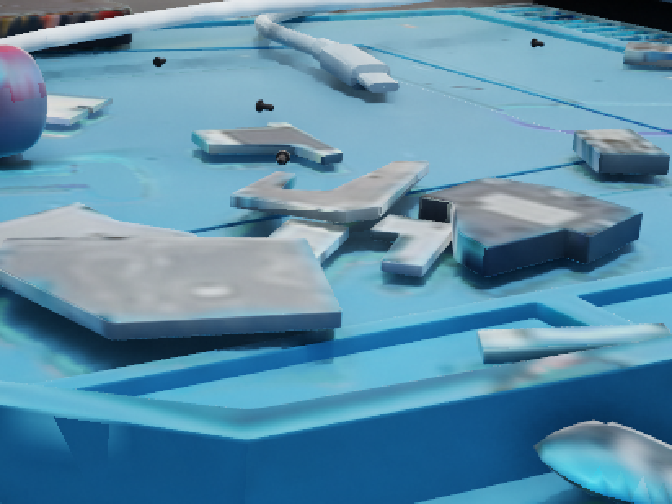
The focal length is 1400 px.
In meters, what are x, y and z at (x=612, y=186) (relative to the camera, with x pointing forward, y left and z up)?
(0.235, -0.046, 0.011)

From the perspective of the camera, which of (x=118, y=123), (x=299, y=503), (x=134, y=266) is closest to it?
(x=299, y=503)

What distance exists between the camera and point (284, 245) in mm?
173

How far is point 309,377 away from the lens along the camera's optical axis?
14.9 cm

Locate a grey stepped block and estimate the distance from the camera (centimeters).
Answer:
(516, 217), 19.1 centimeters

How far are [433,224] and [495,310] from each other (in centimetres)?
3.2

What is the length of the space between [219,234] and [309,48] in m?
0.126

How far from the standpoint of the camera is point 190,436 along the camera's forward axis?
0.113m

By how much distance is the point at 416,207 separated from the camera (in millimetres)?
217

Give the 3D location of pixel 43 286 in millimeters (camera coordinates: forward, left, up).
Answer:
(155, 32, -4)

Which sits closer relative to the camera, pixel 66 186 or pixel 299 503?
pixel 299 503

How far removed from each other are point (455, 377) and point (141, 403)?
2.9 cm

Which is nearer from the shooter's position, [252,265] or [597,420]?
[597,420]

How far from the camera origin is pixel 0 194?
211 mm

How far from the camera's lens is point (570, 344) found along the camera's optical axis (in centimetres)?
14.7

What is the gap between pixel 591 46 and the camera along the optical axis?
0.372 metres

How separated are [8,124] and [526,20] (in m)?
0.217

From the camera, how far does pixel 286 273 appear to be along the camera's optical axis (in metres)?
0.163
